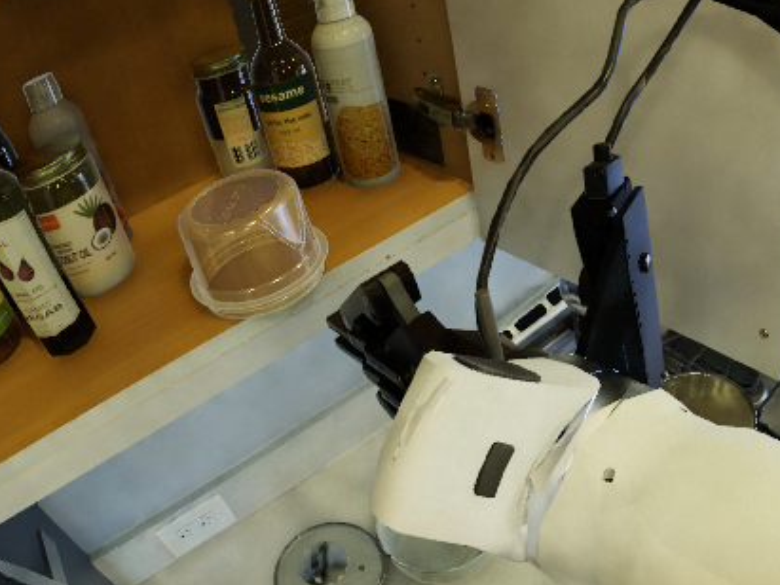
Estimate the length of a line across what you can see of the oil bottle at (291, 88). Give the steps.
True span: about 6.2 cm
Edges: (254, 98), (318, 81)
Apparent span = sqrt((318 - 254)^2 + (98 - 81)^2) = 66 px
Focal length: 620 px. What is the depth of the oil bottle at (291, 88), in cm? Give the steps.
Depth = focal length * true span / apparent span = 620 * 6.2 / 66 = 58.2 cm
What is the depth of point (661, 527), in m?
0.168
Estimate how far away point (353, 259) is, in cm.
50.6
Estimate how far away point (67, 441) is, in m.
0.406
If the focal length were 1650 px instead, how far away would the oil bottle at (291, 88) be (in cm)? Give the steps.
Depth = focal length * true span / apparent span = 1650 * 6.2 / 66 = 155.0 cm
